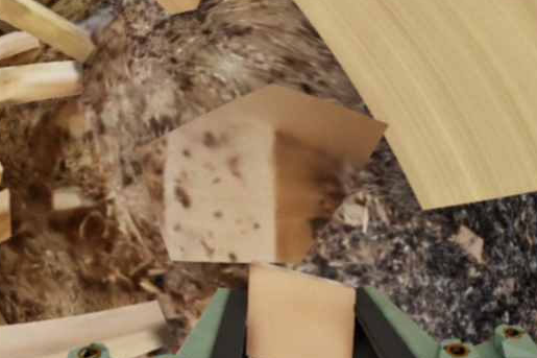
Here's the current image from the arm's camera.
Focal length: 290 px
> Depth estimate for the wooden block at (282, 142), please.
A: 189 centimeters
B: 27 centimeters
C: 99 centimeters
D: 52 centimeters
B
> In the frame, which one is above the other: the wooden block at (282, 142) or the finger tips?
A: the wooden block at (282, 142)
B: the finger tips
A
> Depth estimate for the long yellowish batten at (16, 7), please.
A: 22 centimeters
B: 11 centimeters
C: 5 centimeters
A
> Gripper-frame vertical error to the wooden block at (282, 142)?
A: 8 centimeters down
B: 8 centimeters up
B
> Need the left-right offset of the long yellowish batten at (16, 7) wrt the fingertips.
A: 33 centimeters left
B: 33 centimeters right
A
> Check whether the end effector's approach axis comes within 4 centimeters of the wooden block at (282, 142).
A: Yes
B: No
B
